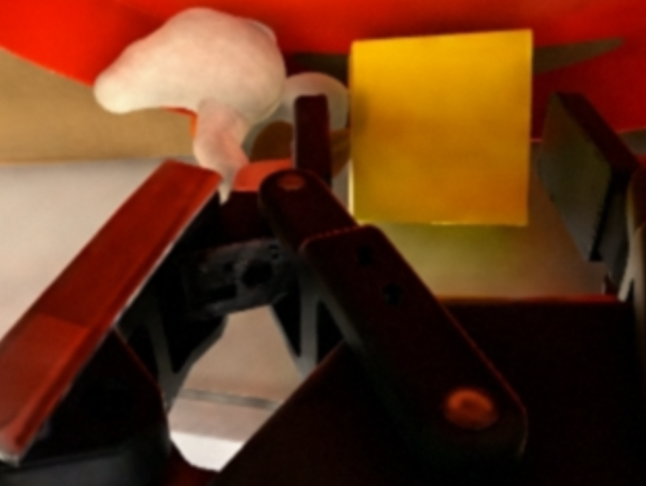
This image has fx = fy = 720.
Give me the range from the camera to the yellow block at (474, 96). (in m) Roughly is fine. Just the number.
0.15
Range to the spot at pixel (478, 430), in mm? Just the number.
75
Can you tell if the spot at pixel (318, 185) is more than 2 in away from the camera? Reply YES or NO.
YES
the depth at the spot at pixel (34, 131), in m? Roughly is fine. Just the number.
0.24
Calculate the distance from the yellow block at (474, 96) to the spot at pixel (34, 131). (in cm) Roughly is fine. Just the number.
16
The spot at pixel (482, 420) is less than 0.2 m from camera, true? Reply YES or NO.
YES
